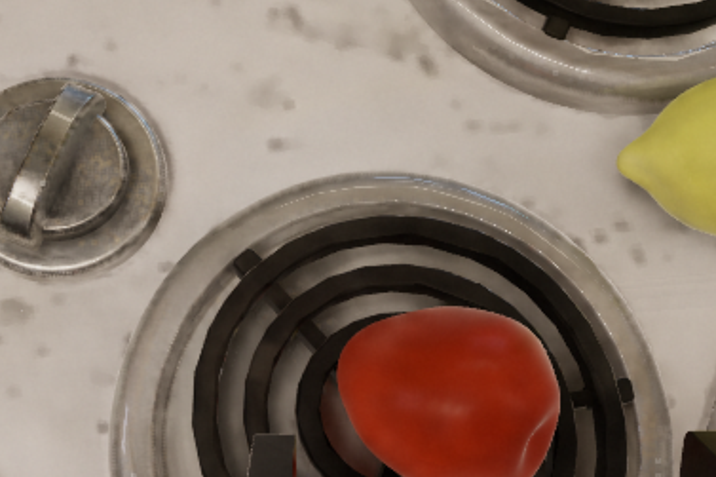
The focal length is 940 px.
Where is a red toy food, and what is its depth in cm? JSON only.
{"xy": [462, 409], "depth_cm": 17.3}
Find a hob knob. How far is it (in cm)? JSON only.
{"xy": [37, 149], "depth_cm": 21.5}
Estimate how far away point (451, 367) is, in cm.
17.5
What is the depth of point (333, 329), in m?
0.226
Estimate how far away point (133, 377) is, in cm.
21.5
